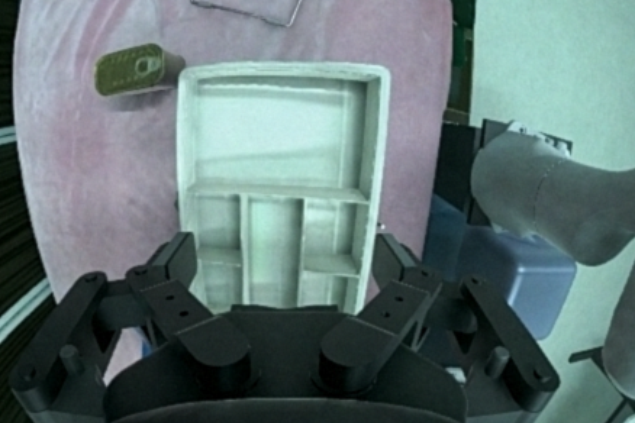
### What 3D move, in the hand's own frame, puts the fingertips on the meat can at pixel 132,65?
Left 17.9 cm, up 13.4 cm, forward 22.7 cm

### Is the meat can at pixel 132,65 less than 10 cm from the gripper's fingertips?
No

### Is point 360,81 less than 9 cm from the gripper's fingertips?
No

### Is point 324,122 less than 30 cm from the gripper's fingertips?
Yes

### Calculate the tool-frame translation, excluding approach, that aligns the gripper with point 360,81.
Right 5.5 cm, up 8.7 cm

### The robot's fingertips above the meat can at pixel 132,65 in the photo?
No

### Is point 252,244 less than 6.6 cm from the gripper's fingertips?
No

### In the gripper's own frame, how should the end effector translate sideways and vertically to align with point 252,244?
Left 2.6 cm, down 4.1 cm

